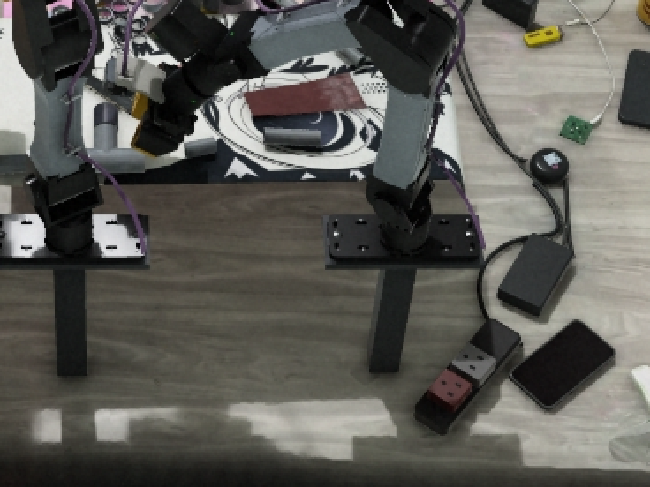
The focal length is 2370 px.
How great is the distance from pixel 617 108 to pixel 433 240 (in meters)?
0.669

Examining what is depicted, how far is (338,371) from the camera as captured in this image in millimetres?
3364

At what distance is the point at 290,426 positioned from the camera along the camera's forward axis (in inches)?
130.14

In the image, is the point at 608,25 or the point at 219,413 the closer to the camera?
the point at 219,413

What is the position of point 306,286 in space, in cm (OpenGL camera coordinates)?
(-2.7, -6.3, -344.7)

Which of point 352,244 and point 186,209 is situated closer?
point 352,244

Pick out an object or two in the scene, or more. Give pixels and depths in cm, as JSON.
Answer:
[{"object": "power strip", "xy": [447, 406], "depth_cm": 329.5}, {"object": "black phone", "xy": [589, 353], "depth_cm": 339.7}, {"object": "black box", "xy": [539, 263], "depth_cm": 346.5}]

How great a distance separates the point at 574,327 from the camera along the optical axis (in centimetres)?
342.3

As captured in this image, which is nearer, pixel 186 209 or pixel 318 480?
pixel 318 480

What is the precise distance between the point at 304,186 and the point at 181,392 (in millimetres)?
412

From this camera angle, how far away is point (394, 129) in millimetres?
2930

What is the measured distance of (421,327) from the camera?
341.8 cm

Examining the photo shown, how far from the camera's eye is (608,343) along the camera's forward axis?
342.2 centimetres

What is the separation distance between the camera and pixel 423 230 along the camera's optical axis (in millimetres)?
3082

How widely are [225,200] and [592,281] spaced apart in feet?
1.828

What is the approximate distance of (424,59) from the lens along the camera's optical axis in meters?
2.795

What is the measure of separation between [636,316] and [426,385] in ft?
1.105

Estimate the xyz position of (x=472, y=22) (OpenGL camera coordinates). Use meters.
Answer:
(0.235, 0.353, -3.771)
